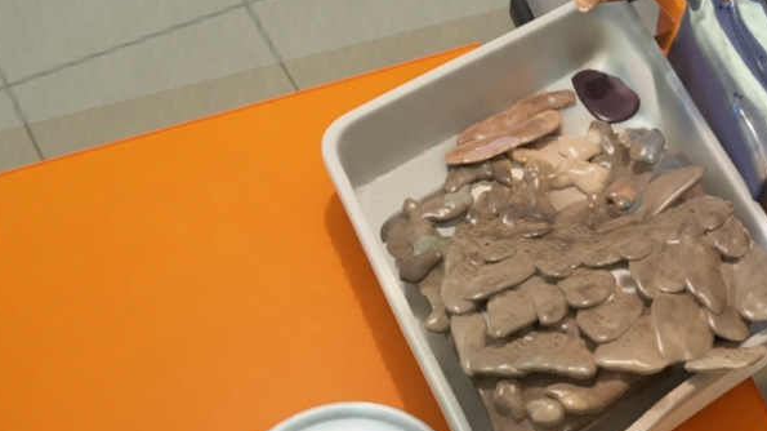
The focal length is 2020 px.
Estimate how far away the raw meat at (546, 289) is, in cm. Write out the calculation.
True size ≈ 29.7 cm
Edge pixels: (444, 334), (734, 209)
Apparent size = √((734 − 444)² + (334 − 209)²) = 316 px
Depth = focal length × true size / apparent size = 2020 × 29.7 / 316 = 189.9 cm
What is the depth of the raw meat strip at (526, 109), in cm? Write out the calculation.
True size ≈ 13.2 cm
Edge pixels: (458, 136), (574, 91)
Apparent size = √((574 − 458)² + (136 − 91)²) = 124 px
Depth = focal length × true size / apparent size = 2020 × 13.2 / 124 = 215.0 cm
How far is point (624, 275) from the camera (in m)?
1.839
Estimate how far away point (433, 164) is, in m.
2.019
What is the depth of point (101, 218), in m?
1.958
